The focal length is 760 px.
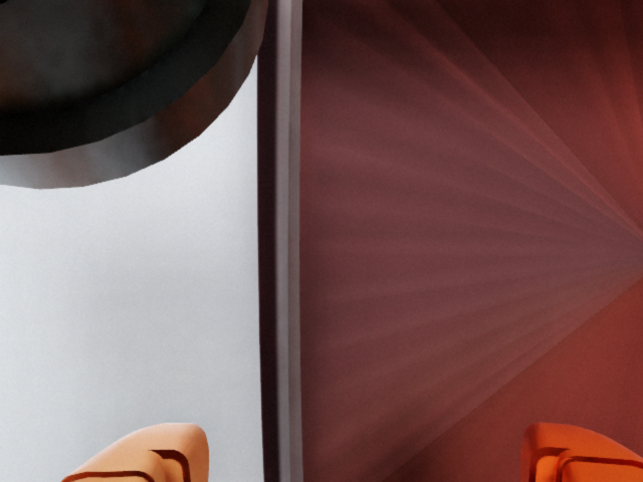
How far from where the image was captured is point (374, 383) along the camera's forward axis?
0.127 metres

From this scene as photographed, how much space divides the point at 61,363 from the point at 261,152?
8.2cm

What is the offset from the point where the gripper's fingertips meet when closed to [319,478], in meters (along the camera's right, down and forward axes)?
(-0.003, 0.022, 0.059)

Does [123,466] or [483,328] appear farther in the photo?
[483,328]

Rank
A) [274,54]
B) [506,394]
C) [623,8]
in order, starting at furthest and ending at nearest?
[506,394]
[623,8]
[274,54]

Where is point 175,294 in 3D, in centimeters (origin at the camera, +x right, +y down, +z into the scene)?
(-2.4, 0.9, 12.4)

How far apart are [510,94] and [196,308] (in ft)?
0.196

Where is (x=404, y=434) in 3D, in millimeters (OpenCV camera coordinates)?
(14, 33, 130)

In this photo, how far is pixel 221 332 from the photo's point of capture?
0.126 meters

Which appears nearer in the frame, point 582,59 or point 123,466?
point 123,466

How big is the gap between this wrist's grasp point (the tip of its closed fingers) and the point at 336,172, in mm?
50

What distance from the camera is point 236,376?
12.9cm

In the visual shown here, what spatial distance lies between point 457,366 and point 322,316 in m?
0.024

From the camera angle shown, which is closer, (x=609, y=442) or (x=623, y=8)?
(x=609, y=442)

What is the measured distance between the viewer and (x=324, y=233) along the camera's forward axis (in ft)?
0.387

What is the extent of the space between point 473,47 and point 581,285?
41 mm

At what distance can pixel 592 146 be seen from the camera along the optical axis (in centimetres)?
11.2

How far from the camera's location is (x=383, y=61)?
109 mm

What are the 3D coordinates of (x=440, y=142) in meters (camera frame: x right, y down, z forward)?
(0.018, -0.015, 0.113)

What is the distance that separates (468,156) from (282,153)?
5.7 centimetres

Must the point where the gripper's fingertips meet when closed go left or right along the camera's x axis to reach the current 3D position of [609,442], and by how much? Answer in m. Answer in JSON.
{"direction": "right", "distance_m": 0.022}

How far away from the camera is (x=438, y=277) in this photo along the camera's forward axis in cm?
12.0

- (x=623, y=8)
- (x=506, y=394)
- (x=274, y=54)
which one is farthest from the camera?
(x=506, y=394)

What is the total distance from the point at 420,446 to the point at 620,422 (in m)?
0.034

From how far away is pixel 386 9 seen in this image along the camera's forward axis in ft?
0.350

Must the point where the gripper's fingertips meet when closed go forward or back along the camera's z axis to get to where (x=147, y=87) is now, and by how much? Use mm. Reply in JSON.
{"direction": "back", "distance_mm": 52}

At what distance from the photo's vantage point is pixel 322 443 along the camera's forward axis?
0.429ft
